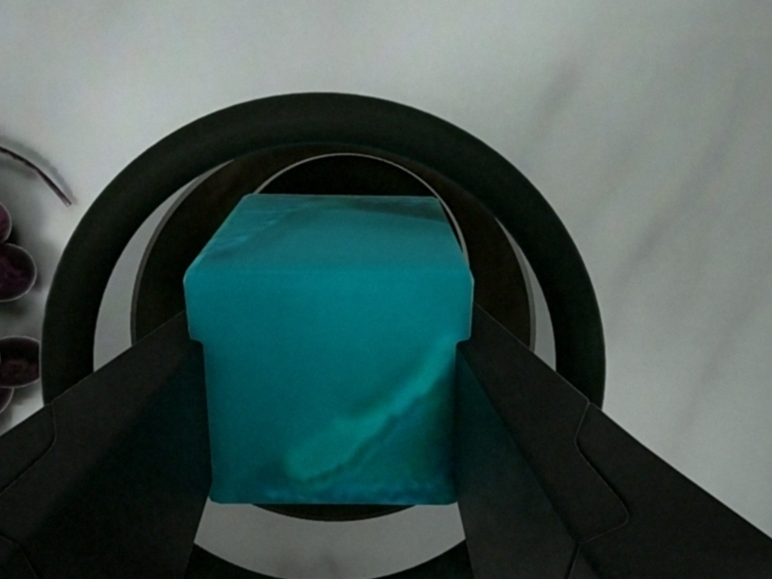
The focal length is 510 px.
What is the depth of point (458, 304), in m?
0.067
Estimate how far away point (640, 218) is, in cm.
17.8
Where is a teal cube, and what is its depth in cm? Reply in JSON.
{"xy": [365, 308], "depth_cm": 6.7}
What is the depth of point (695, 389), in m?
0.186
